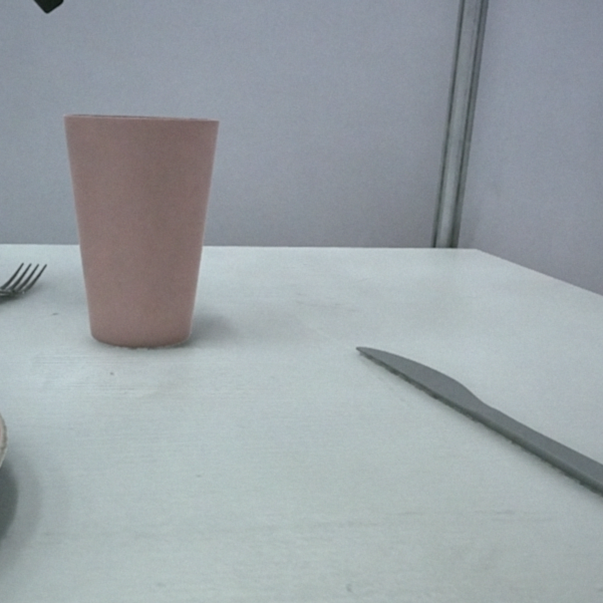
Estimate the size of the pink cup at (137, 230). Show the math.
True span ≈ 12.7 cm
Opposite edges: (133, 347), (141, 116)
Span in the image = √((141 - 133)² + (347 - 116)²) = 231 px
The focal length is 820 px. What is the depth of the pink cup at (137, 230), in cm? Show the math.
Depth = focal length × true span / span in the image = 820 × 12.7 / 231 = 45.1 cm
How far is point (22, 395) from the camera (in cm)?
39.1
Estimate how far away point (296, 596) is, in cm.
23.5
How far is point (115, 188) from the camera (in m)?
0.434
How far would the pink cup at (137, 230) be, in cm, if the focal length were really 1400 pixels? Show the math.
Depth = focal length × true span / span in the image = 1400 × 12.7 / 231 = 77.0 cm
